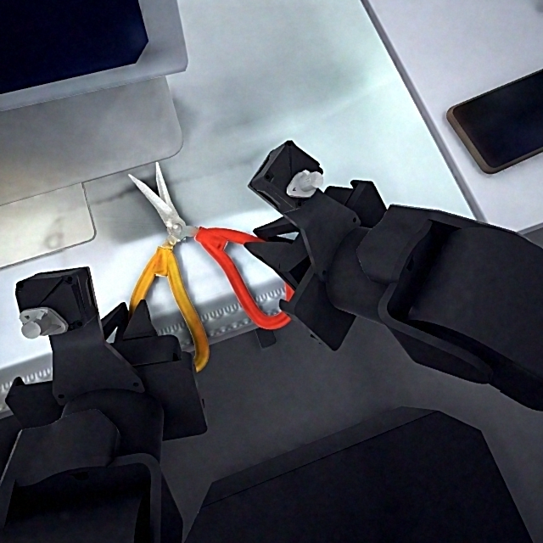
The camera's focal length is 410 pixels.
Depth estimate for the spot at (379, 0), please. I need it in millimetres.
about 431 mm

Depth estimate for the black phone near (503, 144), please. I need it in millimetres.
about 378 mm

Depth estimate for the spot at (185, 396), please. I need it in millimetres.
about 243 mm

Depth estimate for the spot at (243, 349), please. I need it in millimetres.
about 1061 mm

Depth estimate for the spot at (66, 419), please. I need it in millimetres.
about 204 mm

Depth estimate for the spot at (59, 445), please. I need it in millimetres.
about 193 mm

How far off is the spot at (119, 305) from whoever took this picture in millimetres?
about 311 mm

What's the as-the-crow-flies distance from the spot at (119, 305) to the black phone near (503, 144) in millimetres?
about 366 mm

